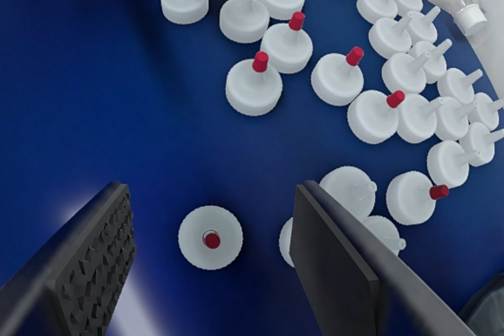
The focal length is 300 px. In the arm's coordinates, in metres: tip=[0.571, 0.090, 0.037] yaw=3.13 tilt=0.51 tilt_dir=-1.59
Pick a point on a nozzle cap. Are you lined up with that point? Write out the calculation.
Nozzle cap: at (194, 251)
Spot straight below the gripper: (211, 227)
Gap right in the picture ≈ -0.009 m
Gap up in the picture ≈ -0.012 m
Picture right, in the arm's axes = (cos(yaw), sin(yaw)) = (cos(3.13), sin(3.13)) = (-1.000, 0.012)
Picture up, in the arm's axes = (-sin(yaw), cos(yaw)) = (-0.012, -1.000)
Move = gap right × picture right + gap up × picture up = -0.009 × (-1.000, 0.012) + (-0.012) × (-0.012, -1.000) = (0.009, 0.012) m
New position = tip + move = (0.571, 0.090) + (0.009, 0.012) = (0.580, 0.102) m
Distance to move = √(0.009² + 0.012²) = 0.015 m
Lined up (within 0.02 m)? 0.015 < 0.02, so yes
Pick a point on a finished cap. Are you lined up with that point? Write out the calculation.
Finished cap: at (242, 16)
Spot straight below the gripper: (211, 227)
Gap right in the picture ≈ 0.019 m
Gap up in the picture ≈ 0.131 m
Picture right, in the arm's axes = (cos(yaw), sin(yaw)) = (cos(3.13), sin(3.13)) = (-1.000, 0.012)
Picture up, in the arm's axes = (-sin(yaw), cos(yaw)) = (-0.012, -1.000)
Move = gap right × picture right + gap up × picture up = 0.019 × (-1.000, 0.012) + 0.131 × (-0.012, -1.000) = (-0.021, -0.131) m
New position = tip + move = (0.571, 0.090) + (-0.021, -0.131) = (0.550, -0.041) m
Distance to move = √((-0.021)² + (-0.131)²) = 0.133 m
Lined up (within 0.02 m)? 0.133 ≥ 0.02, so no
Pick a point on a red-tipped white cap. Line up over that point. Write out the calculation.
Red-tipped white cap: at (367, 106)
Spot straight below the gripper: (211, 227)
Gap right in the picture ≈ 0.095 m
Gap up in the picture ≈ 0.071 m
Picture right, in the arm's axes = (cos(yaw), sin(yaw)) = (cos(3.13), sin(3.13)) = (-1.000, 0.012)
Picture up, in the arm's axes = (-sin(yaw), cos(yaw)) = (-0.012, -1.000)
Move = gap right × picture right + gap up × picture up = 0.095 × (-1.000, 0.012) + 0.071 × (-0.012, -1.000) = (-0.096, -0.070) m
New position = tip + move = (0.571, 0.090) + (-0.096, -0.070) = (0.475, 0.020) m
Distance to move = √((-0.096)² + (-0.070)²) = 0.119 m
Lined up to begin with (within 0.02 m)? 0.119 ≥ 0.02, so no
